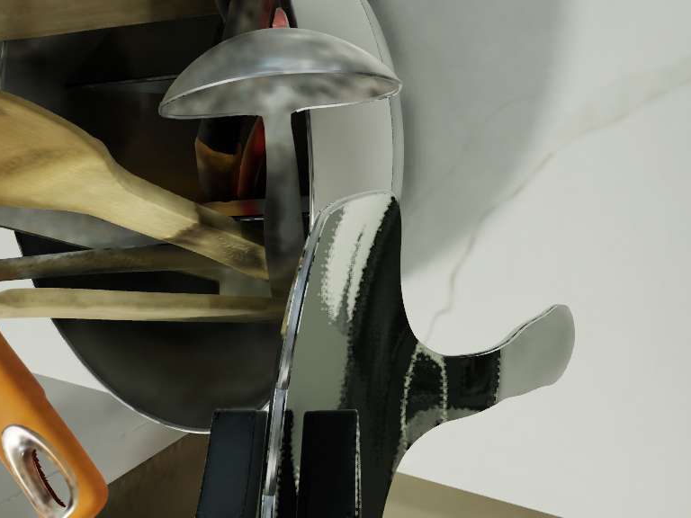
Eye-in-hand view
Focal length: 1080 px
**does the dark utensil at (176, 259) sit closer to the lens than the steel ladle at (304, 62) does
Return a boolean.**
False

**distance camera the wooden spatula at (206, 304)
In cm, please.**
43.2

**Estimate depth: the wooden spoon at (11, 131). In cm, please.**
28.8

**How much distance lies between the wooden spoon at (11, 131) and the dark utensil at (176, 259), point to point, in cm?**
14.4

